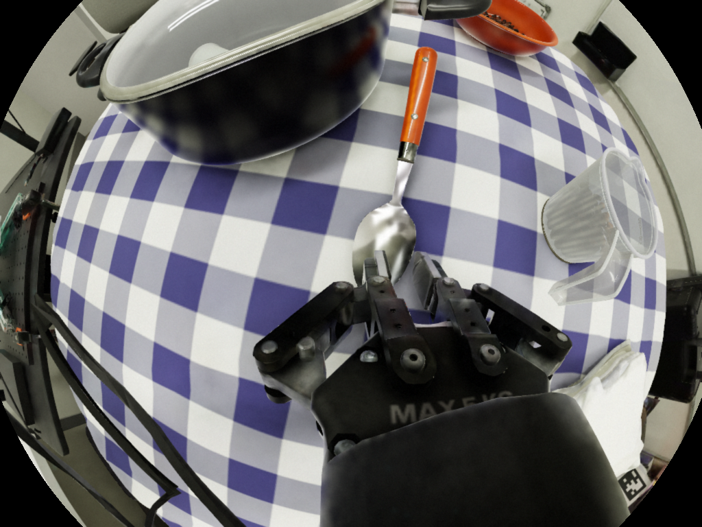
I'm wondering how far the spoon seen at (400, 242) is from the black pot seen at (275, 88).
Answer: I get 5.0 inches.
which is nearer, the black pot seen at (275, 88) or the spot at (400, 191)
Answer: The black pot seen at (275, 88) is nearer.
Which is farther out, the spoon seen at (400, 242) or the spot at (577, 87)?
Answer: The spot at (577, 87) is further.
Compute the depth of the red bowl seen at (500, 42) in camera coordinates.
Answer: About 7.4 inches.
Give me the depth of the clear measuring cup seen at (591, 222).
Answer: Maybe 4.8 inches.
